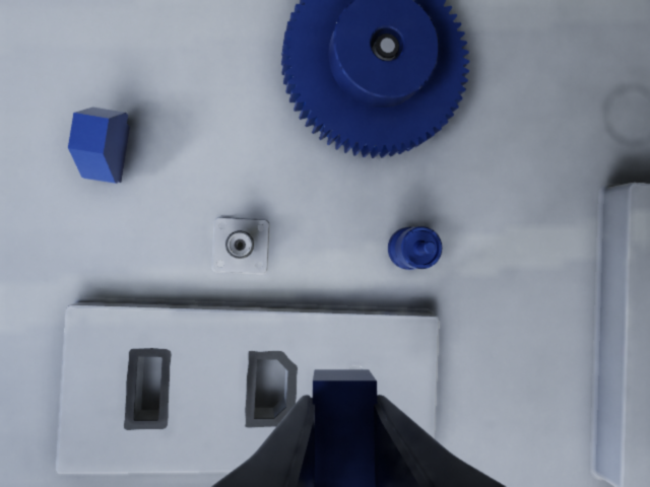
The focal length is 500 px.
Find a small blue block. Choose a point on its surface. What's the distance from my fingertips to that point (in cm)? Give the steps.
Where the fingertips would meet: at (338, 410), depth: about 10.2 cm
Small blue block: at (104, 136), depth: about 13.4 cm
Forward = object depth - fingertip depth = 13.4 - 10.2 = 3.2 cm
Right of the fingertips: about -6.2 cm
Down from the fingertips: about -6.3 cm
Straight-line distance = sqrt(forward^2 + right^2 + down^2) = sqrt(3.2^2 + (-6.2)^2 + (-6.3)^2) = 9.4 cm
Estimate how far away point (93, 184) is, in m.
0.158
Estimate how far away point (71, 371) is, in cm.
14.7
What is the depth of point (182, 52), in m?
0.163
